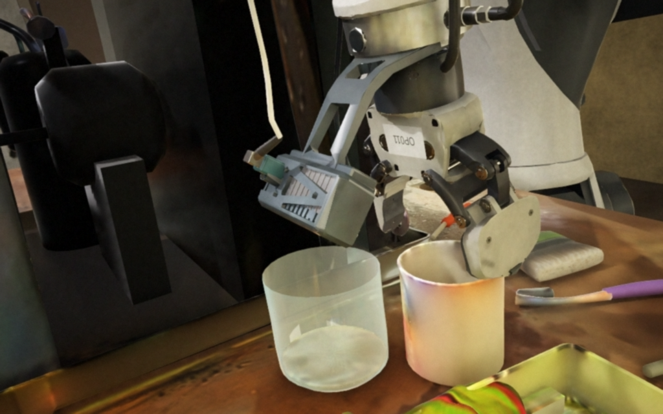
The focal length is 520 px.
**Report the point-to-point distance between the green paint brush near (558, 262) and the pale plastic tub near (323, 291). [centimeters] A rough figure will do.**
around 23 cm

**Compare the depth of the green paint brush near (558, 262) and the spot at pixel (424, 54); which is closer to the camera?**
the spot at pixel (424, 54)

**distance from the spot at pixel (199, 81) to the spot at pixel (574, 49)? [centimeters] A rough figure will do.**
around 63 cm

